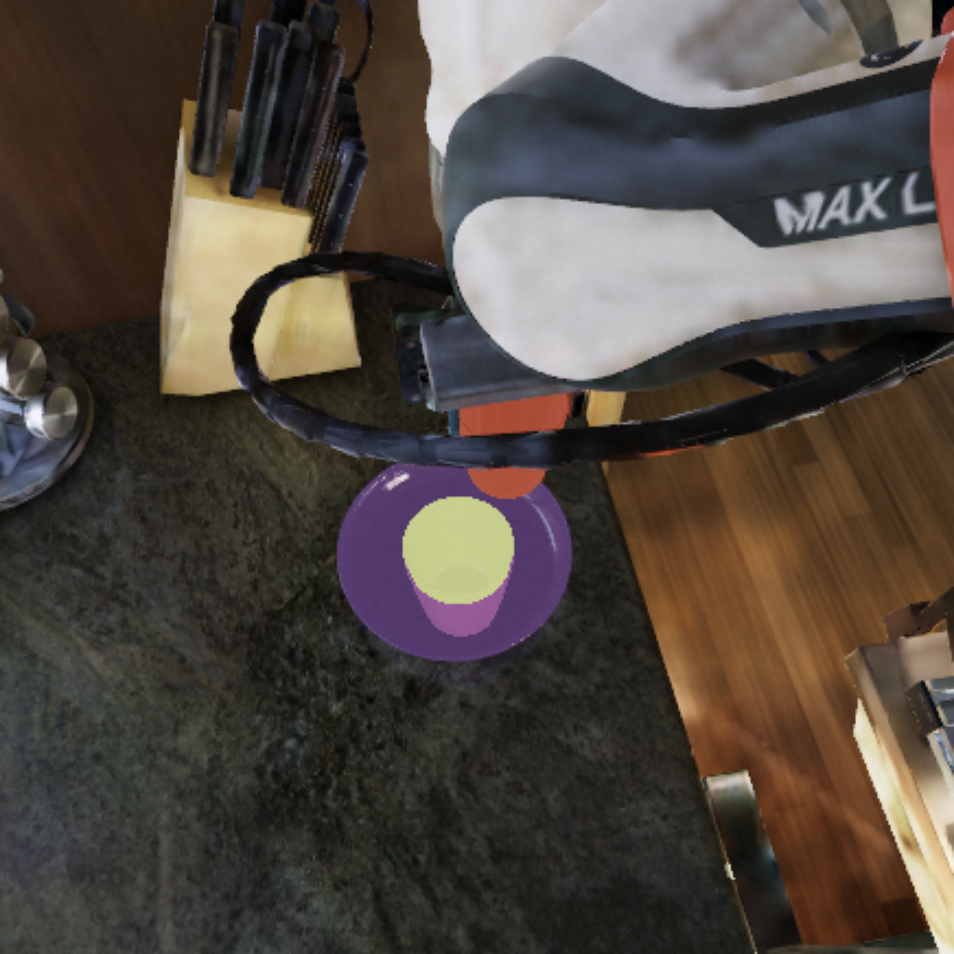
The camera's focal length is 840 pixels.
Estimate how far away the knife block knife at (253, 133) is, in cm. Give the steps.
Actual size ≈ 12.3 cm
Opposite edges: (242, 198), (273, 22)
Size in the image = √((273 - 242)² + (198 - 22)²) = 179 px
Distance = focal length · actual size / size in the image = 840 · 12.3 / 179 = 57.7 cm
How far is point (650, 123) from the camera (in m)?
0.20
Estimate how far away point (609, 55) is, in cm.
22.0
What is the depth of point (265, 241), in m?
0.63
